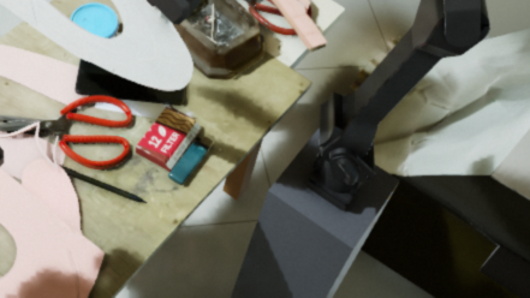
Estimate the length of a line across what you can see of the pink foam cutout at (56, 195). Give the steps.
Physical size ~ 4.6 cm
Opposite edges: (48, 206), (70, 180)
Apparent size = sqrt((70 - 48)**2 + (206 - 180)**2) = 34 px
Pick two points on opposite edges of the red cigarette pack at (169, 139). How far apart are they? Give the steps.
Physical size ~ 6.1 cm
Opposite edges: (151, 126), (186, 151)
Apparent size = sqrt((186 - 151)**2 + (151 - 126)**2) = 43 px
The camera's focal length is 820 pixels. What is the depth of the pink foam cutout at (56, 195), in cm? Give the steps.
Distance = focal length * physical size / apparent size = 820 * 4.6 / 34 = 110.9 cm
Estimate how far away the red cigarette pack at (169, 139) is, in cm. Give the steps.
Distance = focal length * physical size / apparent size = 820 * 6.1 / 43 = 116.3 cm
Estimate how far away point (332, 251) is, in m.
1.145
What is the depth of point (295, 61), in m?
1.310
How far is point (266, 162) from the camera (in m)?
1.903
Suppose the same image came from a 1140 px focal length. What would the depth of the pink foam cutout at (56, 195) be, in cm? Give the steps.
Distance = focal length * physical size / apparent size = 1140 * 4.6 / 34 = 154.2 cm
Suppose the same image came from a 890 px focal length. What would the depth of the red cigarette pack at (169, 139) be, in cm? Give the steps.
Distance = focal length * physical size / apparent size = 890 * 6.1 / 43 = 126.3 cm
